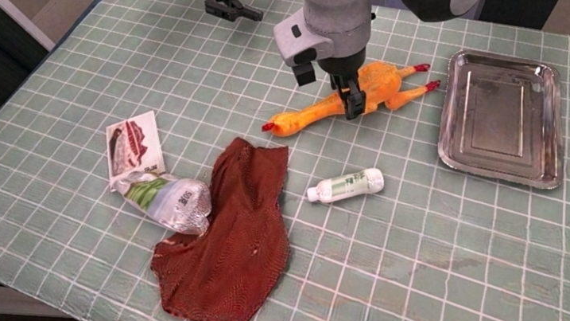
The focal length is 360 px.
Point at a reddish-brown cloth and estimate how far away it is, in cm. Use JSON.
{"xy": [242, 213], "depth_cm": 56.6}
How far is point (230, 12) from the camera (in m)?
0.676
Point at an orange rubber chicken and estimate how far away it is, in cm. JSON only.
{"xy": [388, 83], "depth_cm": 62.0}
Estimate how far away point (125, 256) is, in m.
0.567
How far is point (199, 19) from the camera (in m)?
0.835
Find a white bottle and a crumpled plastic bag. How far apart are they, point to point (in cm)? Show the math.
White bottle: at (334, 186), depth ≈ 55.7 cm
Crumpled plastic bag: at (172, 197), depth ≈ 54.7 cm
Gap in the image plane ≈ 24.4 cm
Depth gap = 55.7 - 54.7 = 1.0 cm
Distance = sqrt(gap in the image plane^2 + depth gap^2) = sqrt(24.4^2 + 1.0^2) = 24.4 cm
